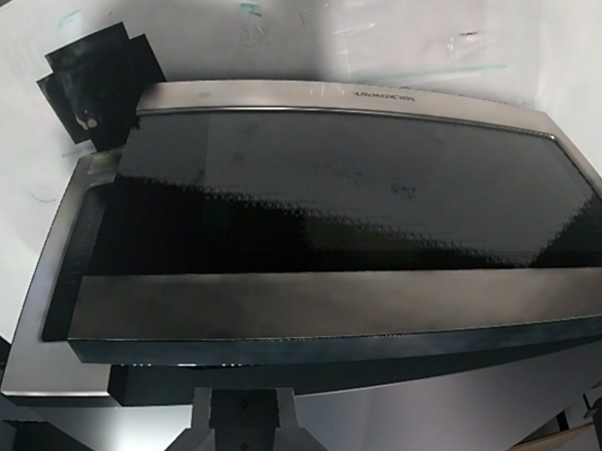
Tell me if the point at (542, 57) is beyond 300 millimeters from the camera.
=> Yes
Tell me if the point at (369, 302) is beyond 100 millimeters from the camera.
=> Yes
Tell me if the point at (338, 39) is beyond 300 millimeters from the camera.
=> Yes
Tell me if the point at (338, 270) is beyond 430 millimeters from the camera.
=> No
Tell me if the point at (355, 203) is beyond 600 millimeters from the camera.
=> No
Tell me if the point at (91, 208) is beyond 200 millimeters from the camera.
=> Yes
